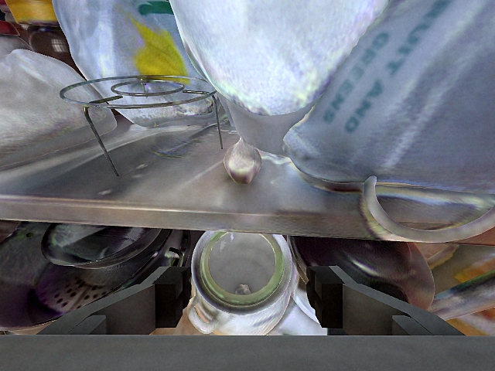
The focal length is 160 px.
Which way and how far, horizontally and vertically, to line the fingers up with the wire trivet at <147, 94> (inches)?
left 4.0 inches / up 5.5 inches
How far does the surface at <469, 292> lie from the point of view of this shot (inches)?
10.0 inches
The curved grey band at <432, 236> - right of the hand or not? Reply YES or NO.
YES
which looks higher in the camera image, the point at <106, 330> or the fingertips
the fingertips
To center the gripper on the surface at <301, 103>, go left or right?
right
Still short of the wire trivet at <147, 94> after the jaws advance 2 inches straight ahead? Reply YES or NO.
YES
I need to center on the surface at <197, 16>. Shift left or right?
left
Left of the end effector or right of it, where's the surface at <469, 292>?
right
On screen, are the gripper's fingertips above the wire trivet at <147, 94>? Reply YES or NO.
NO
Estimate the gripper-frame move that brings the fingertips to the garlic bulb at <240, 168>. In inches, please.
left 0.3 inches / up 2.5 inches / forward 2.7 inches
